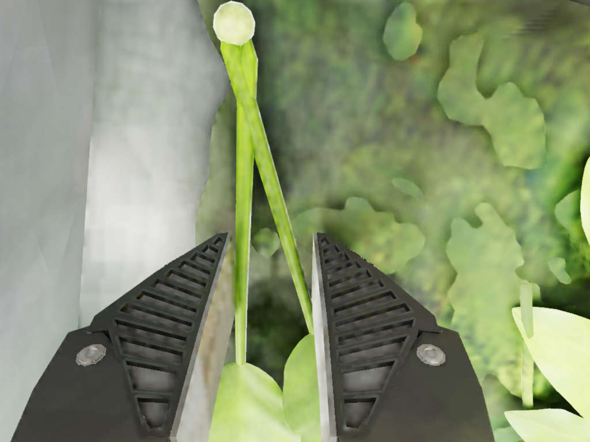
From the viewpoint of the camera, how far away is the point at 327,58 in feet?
0.393

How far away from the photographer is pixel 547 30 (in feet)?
0.390

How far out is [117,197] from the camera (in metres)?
0.143

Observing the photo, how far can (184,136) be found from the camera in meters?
0.135

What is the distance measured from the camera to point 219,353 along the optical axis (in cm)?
10.4

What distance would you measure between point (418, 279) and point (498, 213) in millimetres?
38

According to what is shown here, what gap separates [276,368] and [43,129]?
126mm

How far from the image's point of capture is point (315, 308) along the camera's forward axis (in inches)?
4.43

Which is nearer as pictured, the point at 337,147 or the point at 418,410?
the point at 418,410

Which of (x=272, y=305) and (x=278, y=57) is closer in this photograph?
(x=278, y=57)

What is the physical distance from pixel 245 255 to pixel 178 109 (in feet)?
0.181

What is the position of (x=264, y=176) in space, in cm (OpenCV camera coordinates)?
(-0.8, -1.2, 10.9)

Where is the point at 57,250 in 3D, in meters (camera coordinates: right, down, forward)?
(-0.079, 0.010, 0.131)

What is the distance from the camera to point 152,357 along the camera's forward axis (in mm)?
81

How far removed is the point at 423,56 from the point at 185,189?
0.298ft

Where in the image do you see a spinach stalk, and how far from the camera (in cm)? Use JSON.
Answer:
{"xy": [246, 392], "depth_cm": 14.0}

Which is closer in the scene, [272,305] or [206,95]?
[206,95]

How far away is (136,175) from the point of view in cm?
14.0
